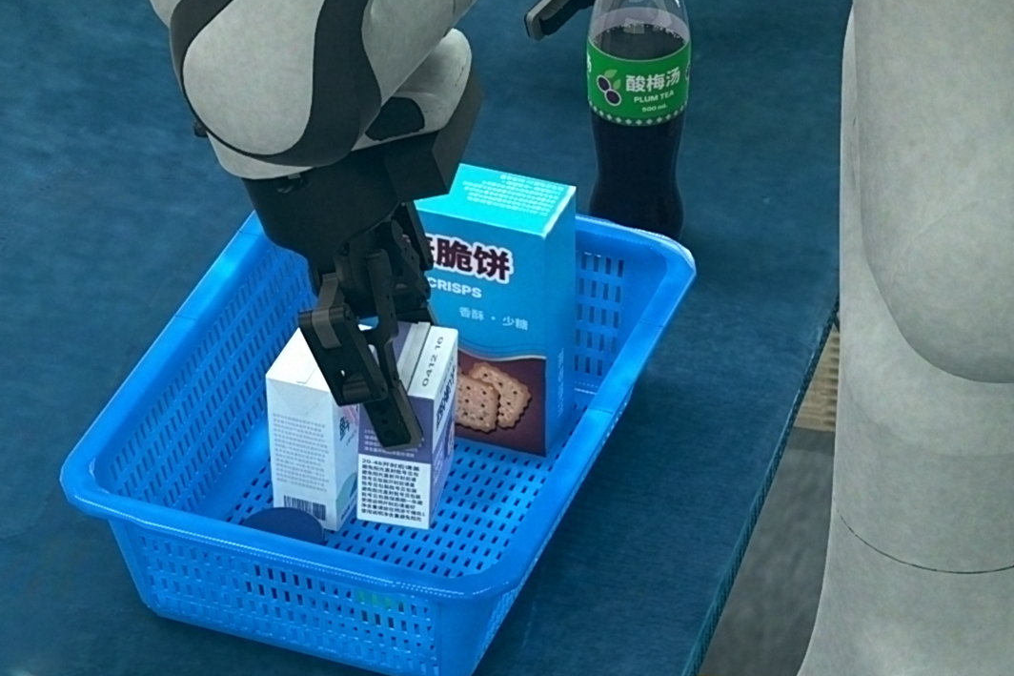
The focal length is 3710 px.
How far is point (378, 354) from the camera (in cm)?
183.7
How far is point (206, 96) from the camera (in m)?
1.640
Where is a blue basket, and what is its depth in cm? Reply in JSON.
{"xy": [182, 534], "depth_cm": 198.1}
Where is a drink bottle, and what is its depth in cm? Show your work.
Pixel: (640, 193)
Endpoints: (588, 85), (689, 85)
Apparent size = 689 - 588 = 101 px
Physical size ≈ 6.2 cm
Distance from the camera = focal length × physical size / apparent size = 3710 × 6.2 / 101 = 227.7 cm
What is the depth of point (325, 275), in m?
1.820
